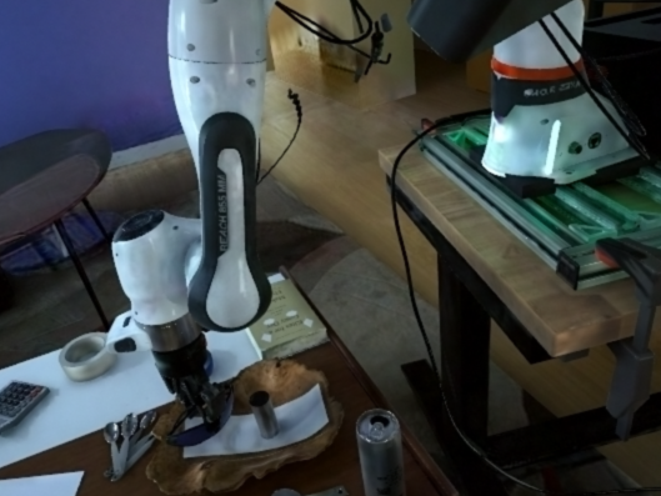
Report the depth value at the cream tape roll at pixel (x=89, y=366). 1057 mm
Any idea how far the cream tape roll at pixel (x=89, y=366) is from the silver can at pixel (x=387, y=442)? 667 mm
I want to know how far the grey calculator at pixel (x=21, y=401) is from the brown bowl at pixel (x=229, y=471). 494 mm
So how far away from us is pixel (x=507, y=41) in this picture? 736 mm
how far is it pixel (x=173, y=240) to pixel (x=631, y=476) 1132 mm
